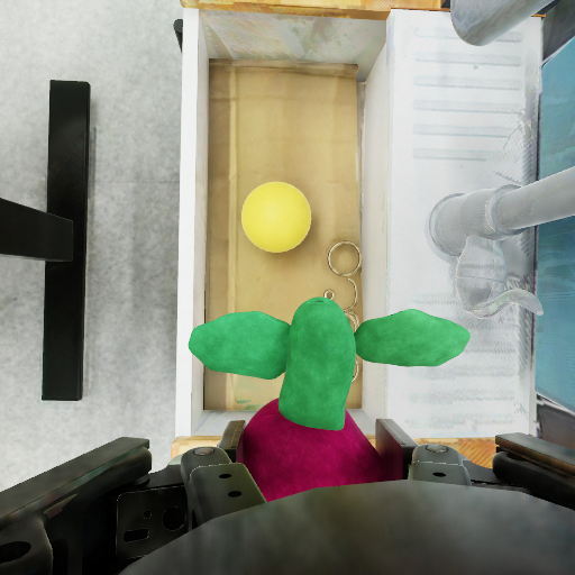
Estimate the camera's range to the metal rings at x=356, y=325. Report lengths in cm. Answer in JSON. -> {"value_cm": 42.6}
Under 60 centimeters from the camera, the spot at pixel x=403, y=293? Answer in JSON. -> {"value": true}
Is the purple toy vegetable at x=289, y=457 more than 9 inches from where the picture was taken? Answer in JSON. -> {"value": false}
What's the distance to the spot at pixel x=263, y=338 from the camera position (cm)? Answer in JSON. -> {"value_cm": 13.2}
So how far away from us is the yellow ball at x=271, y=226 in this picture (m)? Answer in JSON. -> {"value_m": 0.365}
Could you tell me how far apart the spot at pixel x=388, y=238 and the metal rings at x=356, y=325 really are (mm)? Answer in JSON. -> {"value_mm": 116}
